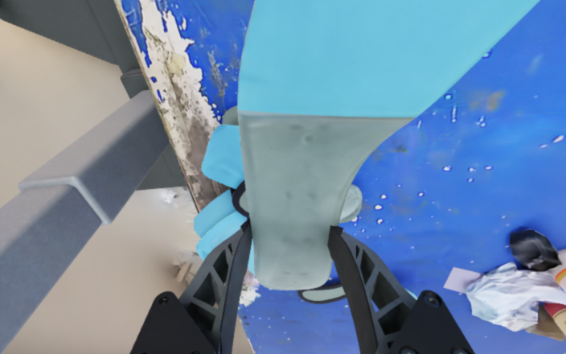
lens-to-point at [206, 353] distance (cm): 7.7
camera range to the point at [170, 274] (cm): 167.8
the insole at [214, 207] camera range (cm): 37.0
